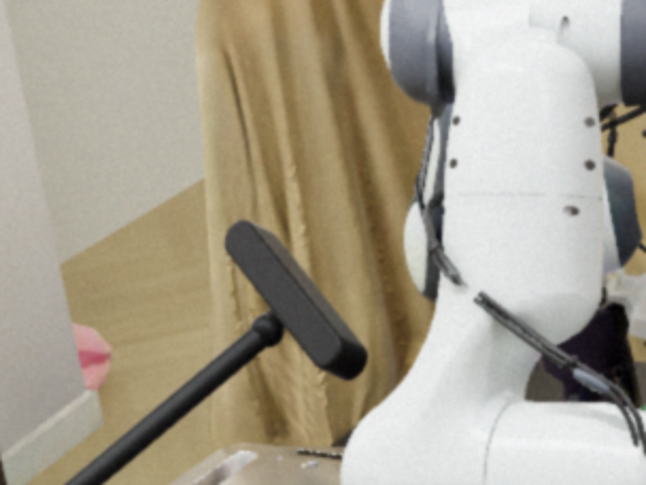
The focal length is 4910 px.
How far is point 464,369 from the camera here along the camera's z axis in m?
3.34

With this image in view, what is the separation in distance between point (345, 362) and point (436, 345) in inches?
10.95

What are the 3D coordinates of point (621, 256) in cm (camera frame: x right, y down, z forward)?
(23.1, 1.1, 380.6)

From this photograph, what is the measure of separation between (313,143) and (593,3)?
1075 millimetres

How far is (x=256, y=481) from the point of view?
4377mm

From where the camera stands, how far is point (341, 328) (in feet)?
11.95

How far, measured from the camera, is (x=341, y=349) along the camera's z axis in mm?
3617

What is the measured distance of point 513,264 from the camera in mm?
3323

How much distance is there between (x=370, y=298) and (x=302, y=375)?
0.320 feet

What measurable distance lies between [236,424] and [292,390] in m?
0.07

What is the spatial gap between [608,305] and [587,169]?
1.875 feet

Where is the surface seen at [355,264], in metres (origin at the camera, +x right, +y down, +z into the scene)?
(0.030, 0.020, 4.498)

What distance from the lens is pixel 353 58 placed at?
4.50 metres

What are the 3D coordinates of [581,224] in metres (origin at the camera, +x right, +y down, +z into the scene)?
(0.175, -0.012, 3.338)

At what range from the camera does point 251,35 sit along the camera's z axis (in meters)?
4.40

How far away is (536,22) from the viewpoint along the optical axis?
134.32 inches

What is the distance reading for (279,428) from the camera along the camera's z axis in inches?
178.68
